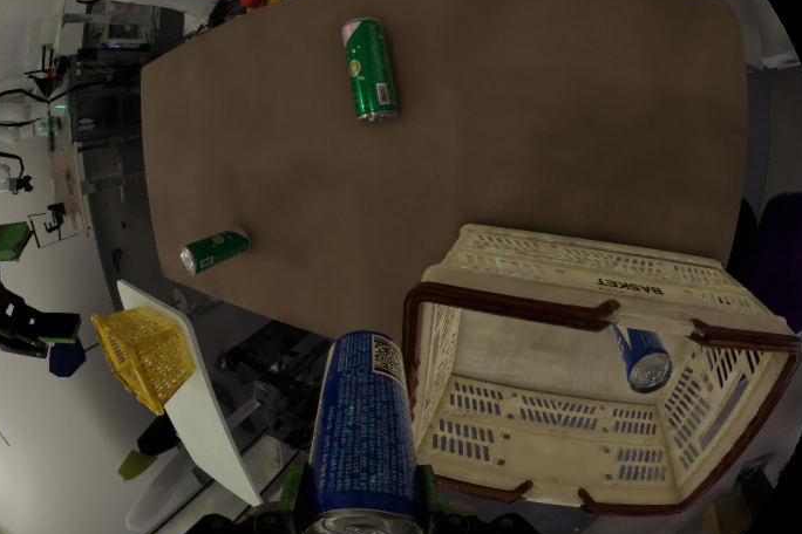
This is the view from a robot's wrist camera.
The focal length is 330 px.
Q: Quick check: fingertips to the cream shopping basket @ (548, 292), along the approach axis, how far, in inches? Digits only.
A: 3
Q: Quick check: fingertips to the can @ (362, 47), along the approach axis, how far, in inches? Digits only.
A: 8
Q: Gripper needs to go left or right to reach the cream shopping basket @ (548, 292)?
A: right
